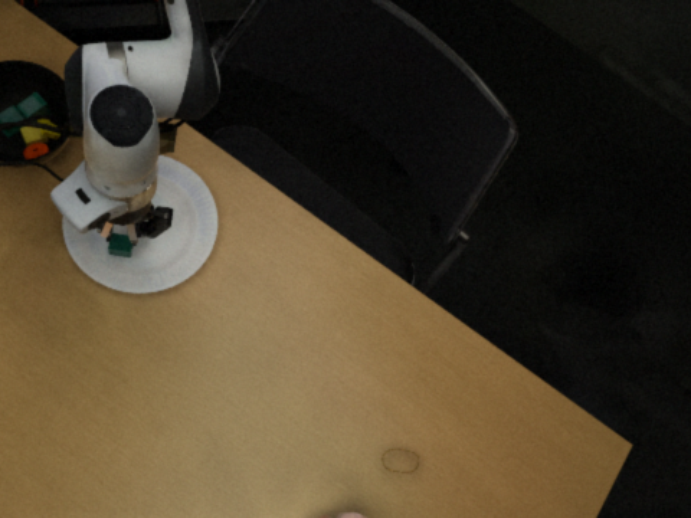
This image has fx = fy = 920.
What's the camera depth reading for the spot at pixel column 330, row 156? Roughly is fine.
2.7 m
What's the camera depth reading for the green block at column 32, row 101? Roughly is fine.
1.4 m
What's the camera depth reading for the chair at column 436, row 123? Roughly is fine.
1.5 m
What's the camera depth reading for the spot at pixel column 375, row 243? Roughly is fine.
1.7 m
What's the camera depth reading for the spot at pixel column 671, row 262? Roughly is fine.
2.8 m
